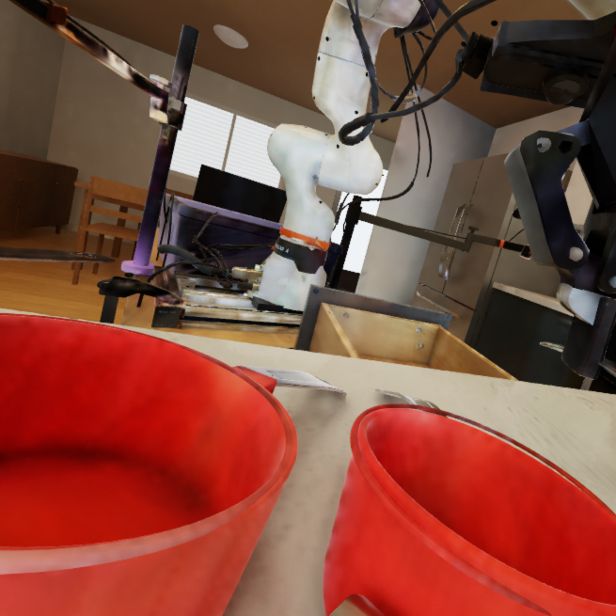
How far back is the point at 261,418 relative to the point at 468,550, as seen by the camera? Answer: That's about 46 millimetres.
depth of the point at 190,393 Answer: 107 millimetres or so.
Say the depth of the point at 346,166. Answer: That's 630 millimetres.
Depth reading at the point at 489,429? Answer: Roughly 96 millimetres.
Determine the distance from the point at 261,418 to the point at 468,550. Answer: They're about 58 millimetres apart.
